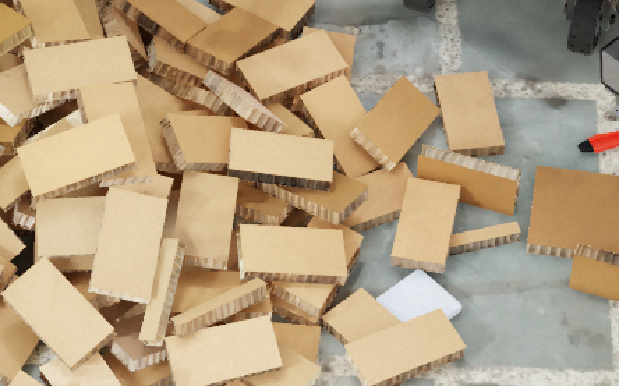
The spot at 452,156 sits 15 ft from the camera.
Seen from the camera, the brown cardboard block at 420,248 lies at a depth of 15 ft.
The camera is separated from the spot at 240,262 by 15 ft.
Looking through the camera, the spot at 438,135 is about 16 ft away.
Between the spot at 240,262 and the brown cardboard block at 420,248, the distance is 1 ft.
